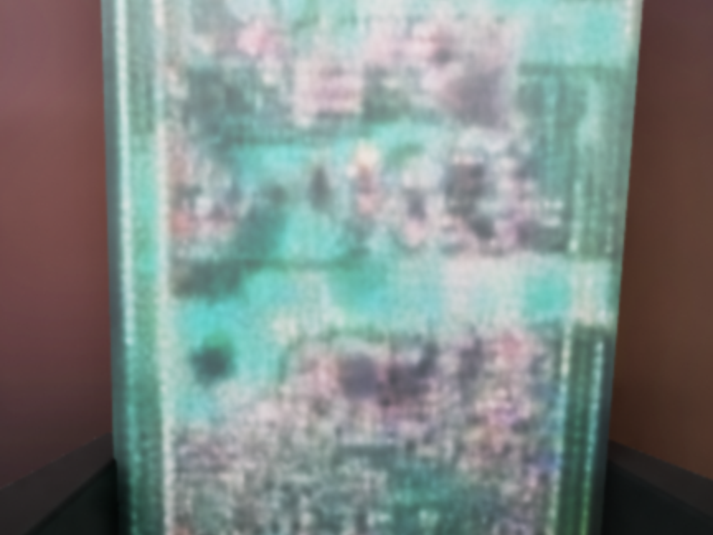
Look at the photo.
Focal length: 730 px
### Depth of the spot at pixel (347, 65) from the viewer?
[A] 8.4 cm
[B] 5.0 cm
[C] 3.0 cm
[A]

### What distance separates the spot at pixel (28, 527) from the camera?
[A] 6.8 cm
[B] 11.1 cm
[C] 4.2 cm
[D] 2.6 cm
[A]

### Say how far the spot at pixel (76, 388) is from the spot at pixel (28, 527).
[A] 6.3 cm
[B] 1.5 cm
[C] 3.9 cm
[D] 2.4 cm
[A]

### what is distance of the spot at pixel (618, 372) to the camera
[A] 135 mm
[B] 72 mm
[A]

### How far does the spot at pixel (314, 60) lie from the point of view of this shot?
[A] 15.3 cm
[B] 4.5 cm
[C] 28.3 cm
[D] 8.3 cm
[D]

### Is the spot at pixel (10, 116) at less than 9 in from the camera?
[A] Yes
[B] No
[A]

